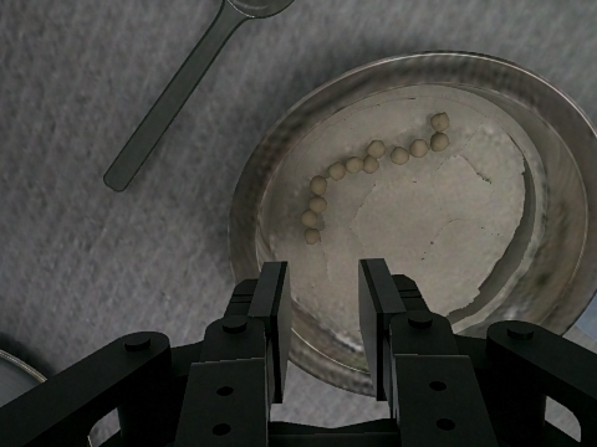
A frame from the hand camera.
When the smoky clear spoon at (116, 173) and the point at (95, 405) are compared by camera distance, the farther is the smoky clear spoon at (116, 173).
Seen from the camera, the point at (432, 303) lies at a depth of 22.7 centimetres.
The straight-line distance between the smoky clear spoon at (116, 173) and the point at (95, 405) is 14.7 centimetres.
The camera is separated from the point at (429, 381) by 8.4 centimetres.
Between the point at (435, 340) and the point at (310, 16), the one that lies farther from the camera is the point at (310, 16).
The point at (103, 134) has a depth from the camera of 22.2 centimetres.
